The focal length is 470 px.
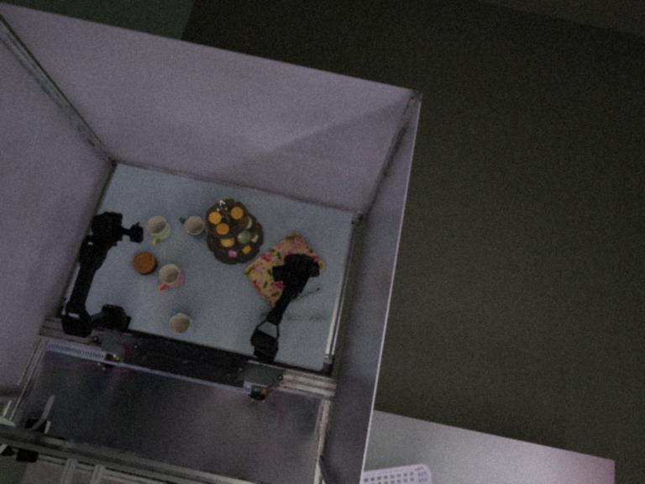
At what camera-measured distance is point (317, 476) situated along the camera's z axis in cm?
182.6

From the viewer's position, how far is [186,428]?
184.6cm

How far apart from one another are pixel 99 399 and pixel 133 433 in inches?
7.50

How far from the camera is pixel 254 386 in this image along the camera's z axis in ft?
6.254

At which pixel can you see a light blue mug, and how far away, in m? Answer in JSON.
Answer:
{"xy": [186, 327], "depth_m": 1.952}

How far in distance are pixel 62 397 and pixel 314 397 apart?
3.262ft

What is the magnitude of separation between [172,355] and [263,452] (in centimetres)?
53.0

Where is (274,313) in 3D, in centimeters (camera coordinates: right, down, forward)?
(-16.3, 24.2, 158.2)

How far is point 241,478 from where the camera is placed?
95.1 centimetres

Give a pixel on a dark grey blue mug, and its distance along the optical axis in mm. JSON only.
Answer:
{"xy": [195, 222], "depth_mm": 2043}

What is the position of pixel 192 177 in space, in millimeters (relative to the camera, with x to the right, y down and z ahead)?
(-602, -298, 2181)

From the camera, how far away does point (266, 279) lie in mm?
2037

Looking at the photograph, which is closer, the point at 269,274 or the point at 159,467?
the point at 159,467

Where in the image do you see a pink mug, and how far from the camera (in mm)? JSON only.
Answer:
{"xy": [170, 276], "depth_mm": 2013}

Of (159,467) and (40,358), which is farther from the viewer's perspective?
(40,358)

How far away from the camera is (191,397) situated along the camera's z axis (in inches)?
74.09

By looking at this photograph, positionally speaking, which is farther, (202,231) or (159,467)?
(202,231)

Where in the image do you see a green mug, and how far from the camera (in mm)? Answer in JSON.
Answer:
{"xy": [152, 225], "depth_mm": 2031}

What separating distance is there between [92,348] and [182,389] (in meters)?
0.407

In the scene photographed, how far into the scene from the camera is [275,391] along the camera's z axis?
1907 millimetres

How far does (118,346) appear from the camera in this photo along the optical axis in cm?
191.9
